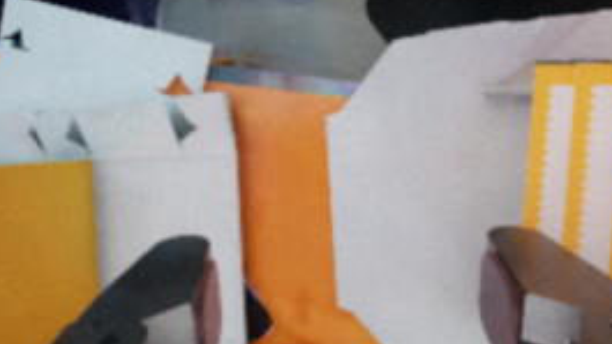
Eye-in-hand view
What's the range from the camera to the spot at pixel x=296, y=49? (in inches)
50.4
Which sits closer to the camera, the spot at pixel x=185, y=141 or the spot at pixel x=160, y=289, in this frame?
spot at pixel x=160, y=289
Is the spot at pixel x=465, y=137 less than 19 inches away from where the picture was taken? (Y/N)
Y.
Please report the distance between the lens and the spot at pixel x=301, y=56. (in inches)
50.2
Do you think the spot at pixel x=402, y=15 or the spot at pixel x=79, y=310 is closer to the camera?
spot at pixel x=79, y=310
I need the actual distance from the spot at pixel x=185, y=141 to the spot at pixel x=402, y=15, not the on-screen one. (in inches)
27.5
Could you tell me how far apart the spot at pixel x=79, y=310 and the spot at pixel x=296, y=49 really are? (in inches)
39.6
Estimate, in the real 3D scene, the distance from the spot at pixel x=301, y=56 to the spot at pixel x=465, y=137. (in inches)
40.0
